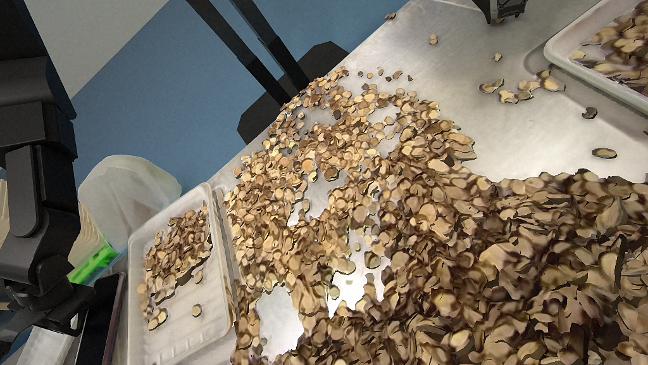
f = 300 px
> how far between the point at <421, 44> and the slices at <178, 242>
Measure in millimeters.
about 523 millimeters
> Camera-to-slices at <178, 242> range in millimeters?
about 512 millimeters
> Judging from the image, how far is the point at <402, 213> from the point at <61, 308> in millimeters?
about 564 millimeters
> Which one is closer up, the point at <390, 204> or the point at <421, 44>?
the point at <390, 204>
